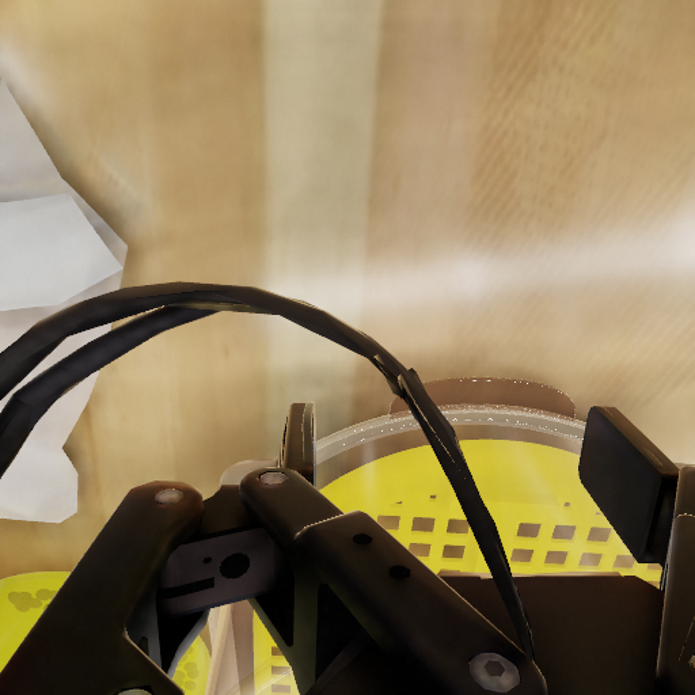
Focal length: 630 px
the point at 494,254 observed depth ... 16 centimeters
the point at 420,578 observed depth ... 8 centimeters
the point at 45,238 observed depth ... 15 centimeters
